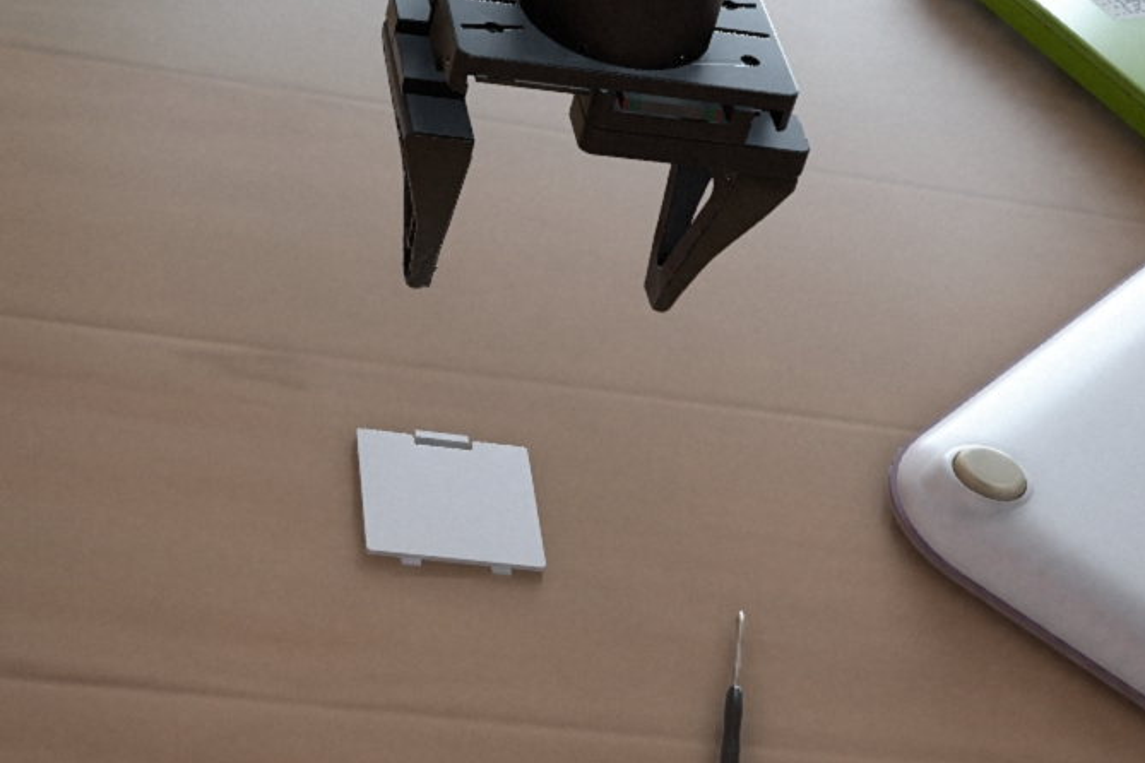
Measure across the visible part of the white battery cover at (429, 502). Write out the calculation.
Actual size ≈ 5.9 cm
Edges: (361, 502), (535, 502)
Size in the image = 535 − 361 = 174 px
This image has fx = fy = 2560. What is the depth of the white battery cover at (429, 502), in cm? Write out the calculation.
Depth = focal length × actual size / size in the image = 2560 × 5.9 / 174 = 86.8 cm
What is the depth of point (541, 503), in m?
0.852
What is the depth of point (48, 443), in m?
0.811
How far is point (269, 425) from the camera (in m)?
0.847
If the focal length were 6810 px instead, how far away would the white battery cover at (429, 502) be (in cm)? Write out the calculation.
Depth = focal length × actual size / size in the image = 6810 × 5.9 / 174 = 230.9 cm
